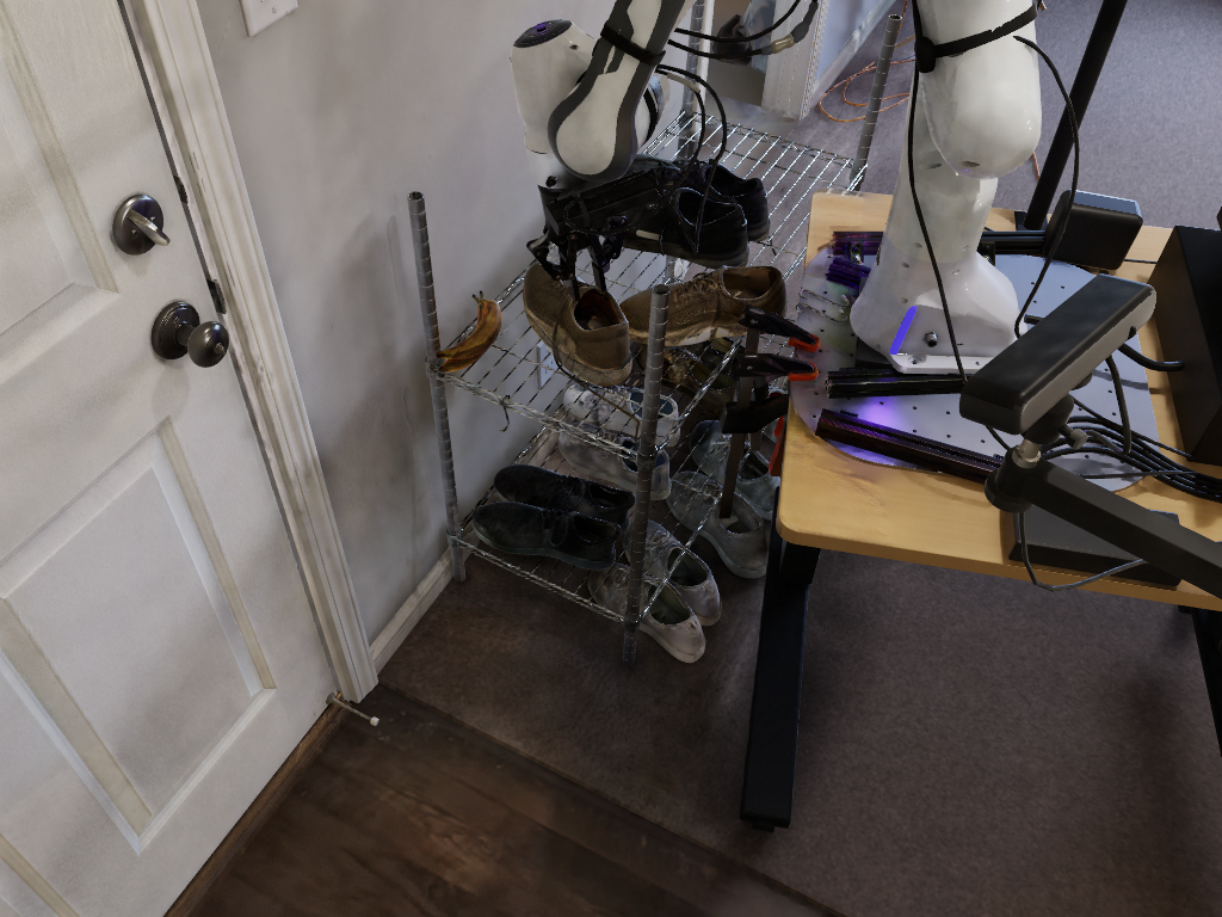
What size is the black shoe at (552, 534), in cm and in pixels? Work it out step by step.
Actual size ≈ 27.5 cm
Edge pixels: (472, 518), (614, 547)
Size in pixels = √((614 − 472)² + (547 − 518)²) = 145 px
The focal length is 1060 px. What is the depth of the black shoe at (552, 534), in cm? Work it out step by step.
Depth = focal length × actual size ÷ size in pixels = 1060 × 27.5 ÷ 145 = 201.0 cm
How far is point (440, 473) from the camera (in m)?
1.911
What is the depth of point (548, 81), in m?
1.190
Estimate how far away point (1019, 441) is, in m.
1.277
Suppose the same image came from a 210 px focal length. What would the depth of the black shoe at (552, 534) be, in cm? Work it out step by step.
Depth = focal length × actual size ÷ size in pixels = 210 × 27.5 ÷ 145 = 39.8 cm
